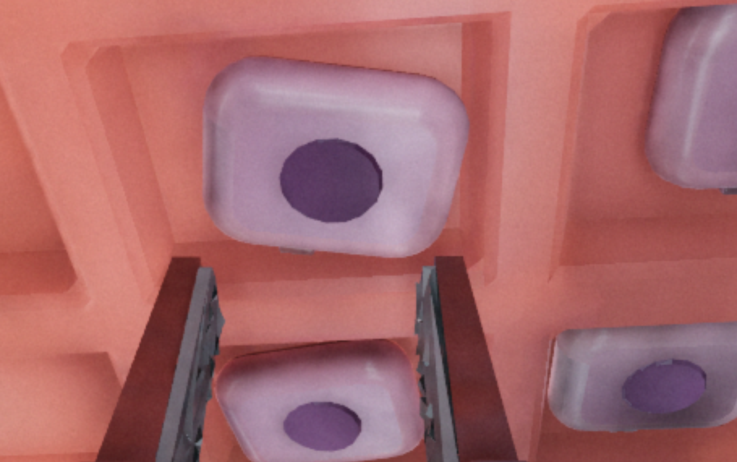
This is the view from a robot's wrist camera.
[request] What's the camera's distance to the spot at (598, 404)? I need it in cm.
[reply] 17.7 cm
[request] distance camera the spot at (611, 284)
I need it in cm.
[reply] 15.2 cm
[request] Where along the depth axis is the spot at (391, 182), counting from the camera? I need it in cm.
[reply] 13.7 cm
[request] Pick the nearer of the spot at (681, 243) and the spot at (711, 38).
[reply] the spot at (711, 38)
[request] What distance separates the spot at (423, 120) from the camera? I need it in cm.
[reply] 12.9 cm
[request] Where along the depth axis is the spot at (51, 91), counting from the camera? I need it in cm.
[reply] 12.4 cm
